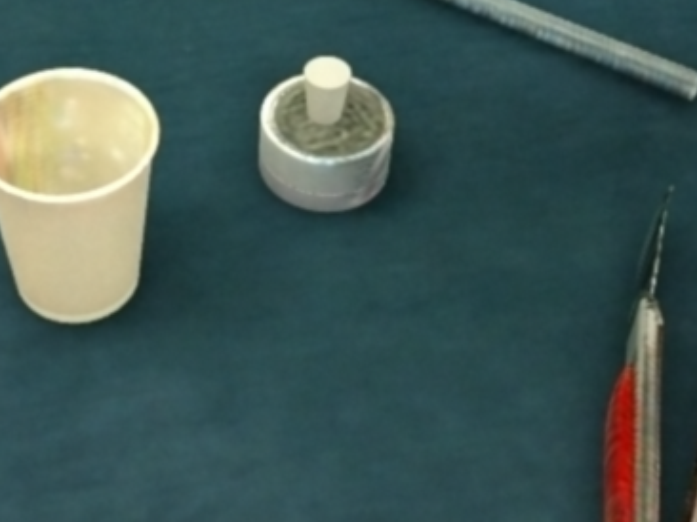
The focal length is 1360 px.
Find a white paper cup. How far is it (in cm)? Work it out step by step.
Pixel: (88, 159)
Opposite edges: (42, 72), (122, 304)
Apparent span = sqrt((122 - 42)^2 + (304 - 72)^2) = 245 px
True span ≈ 10.5 cm
Depth = focal length * true span / apparent span = 1360 * 10.5 / 245 = 58.3 cm
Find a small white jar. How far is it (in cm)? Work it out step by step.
Pixel: (326, 160)
Opposite edges: (261, 132), (392, 137)
Apparent span = sqrt((392 - 261)^2 + (137 - 132)^2) = 131 px
True span ≈ 5.9 cm
Depth = focal length * true span / apparent span = 1360 * 5.9 / 131 = 61.3 cm
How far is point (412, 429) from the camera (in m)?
0.537
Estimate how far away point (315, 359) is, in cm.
56.3
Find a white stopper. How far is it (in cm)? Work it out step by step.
Pixel: (328, 88)
Opposite edges: (327, 57), (327, 123)
Apparent span = 123 - 57 = 66 px
True span ≈ 3.0 cm
Depth = focal length * true span / apparent span = 1360 * 3.0 / 66 = 61.8 cm
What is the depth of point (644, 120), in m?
0.665
